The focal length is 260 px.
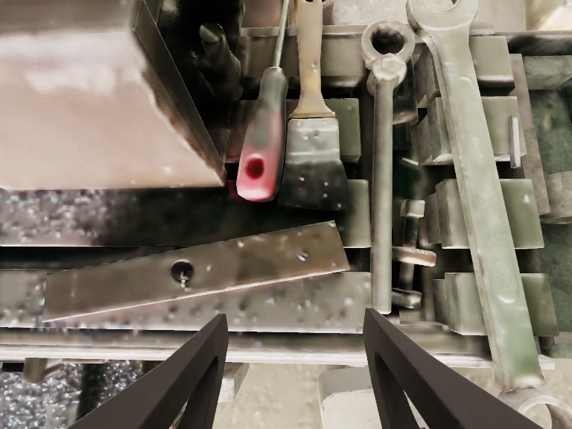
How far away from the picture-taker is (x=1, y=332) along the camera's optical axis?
0.182 meters

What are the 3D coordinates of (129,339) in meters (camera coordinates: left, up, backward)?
(0.106, -0.085, -0.178)

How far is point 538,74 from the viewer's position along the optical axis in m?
0.216

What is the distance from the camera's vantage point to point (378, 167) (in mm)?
178

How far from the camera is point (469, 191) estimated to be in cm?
16.4

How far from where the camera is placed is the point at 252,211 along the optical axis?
17.7 centimetres

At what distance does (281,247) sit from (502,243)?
0.431 ft

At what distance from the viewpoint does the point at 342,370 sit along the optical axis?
1006 millimetres

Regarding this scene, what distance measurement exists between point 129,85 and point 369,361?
12.4 cm

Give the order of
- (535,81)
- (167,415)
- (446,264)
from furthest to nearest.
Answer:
(535,81)
(446,264)
(167,415)

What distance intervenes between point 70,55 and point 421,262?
18.7cm

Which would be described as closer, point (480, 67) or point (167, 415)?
point (167, 415)

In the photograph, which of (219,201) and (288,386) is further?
(288,386)

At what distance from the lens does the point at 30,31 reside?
64 mm

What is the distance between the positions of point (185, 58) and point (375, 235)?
0.185 meters

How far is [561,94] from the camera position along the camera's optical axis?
234mm

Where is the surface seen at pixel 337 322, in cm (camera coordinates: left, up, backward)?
(-3.2, -6.6, -16.1)
